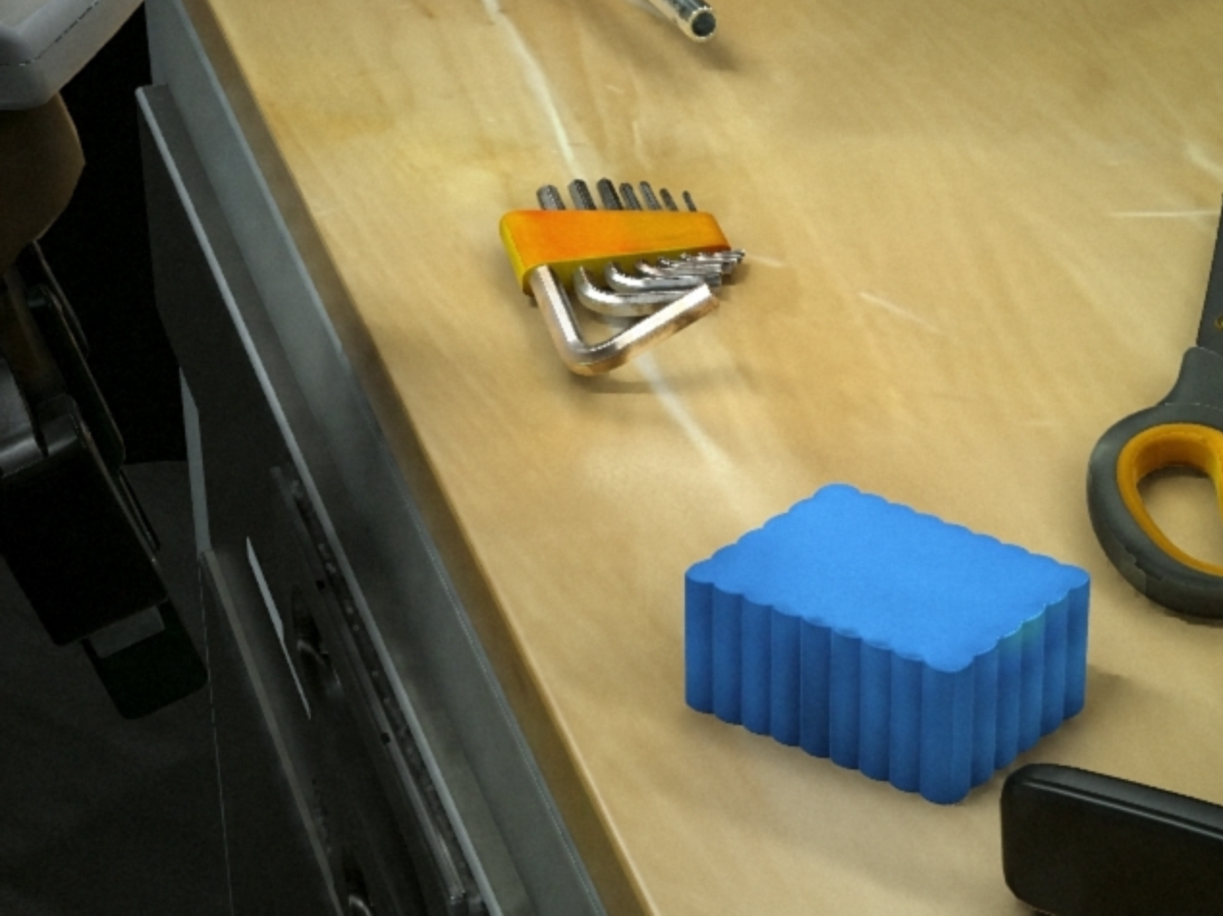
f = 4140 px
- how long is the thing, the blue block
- 7.8 centimeters or so.
